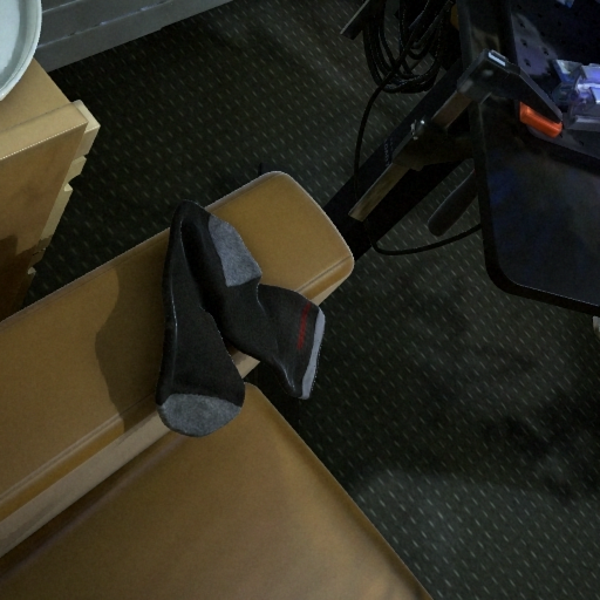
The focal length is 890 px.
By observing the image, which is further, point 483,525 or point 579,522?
point 579,522

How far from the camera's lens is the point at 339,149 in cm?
175.3

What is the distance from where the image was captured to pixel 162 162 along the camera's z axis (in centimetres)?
154.3

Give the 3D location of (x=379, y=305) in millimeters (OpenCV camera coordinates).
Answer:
(144, 10, 1618)

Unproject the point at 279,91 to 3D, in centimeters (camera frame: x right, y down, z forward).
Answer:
(-4.0, -41.0, 175.0)

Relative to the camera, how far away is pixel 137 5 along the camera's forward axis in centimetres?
133.0

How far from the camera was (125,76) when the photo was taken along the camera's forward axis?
1.593 m

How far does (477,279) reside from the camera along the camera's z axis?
5.786 ft

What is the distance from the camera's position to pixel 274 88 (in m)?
1.749

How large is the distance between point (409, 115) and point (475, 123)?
0.275 m

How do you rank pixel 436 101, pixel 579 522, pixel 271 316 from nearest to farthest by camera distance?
pixel 271 316 < pixel 436 101 < pixel 579 522

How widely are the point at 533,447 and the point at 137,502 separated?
1.023 meters

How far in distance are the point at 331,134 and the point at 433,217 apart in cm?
86.4

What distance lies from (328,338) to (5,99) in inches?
39.12

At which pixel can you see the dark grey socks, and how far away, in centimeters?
(195, 382), 57.2 centimeters

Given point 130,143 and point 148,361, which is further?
point 130,143

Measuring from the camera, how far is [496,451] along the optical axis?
1587 mm

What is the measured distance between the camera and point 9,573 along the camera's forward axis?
0.726 m
